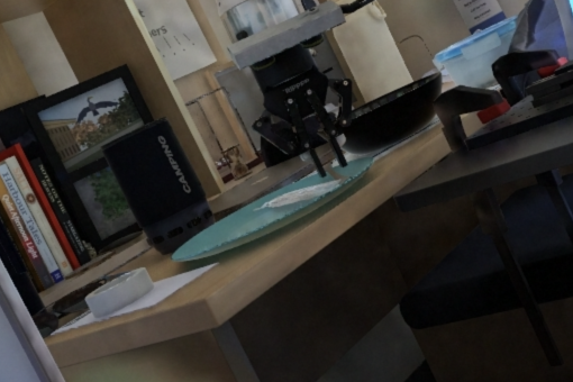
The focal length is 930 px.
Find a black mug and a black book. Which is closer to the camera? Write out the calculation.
Black mug: pixel (172, 197), depth ≈ 129.2 cm
Black book: pixel (57, 211), depth ≈ 148.4 cm
Compare the depths: 129.2 < 148.4
Answer: black mug
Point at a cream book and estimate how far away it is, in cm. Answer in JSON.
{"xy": [43, 225], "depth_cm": 146.4}
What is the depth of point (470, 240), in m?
1.79
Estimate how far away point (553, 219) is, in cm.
166.6
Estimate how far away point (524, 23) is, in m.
1.27
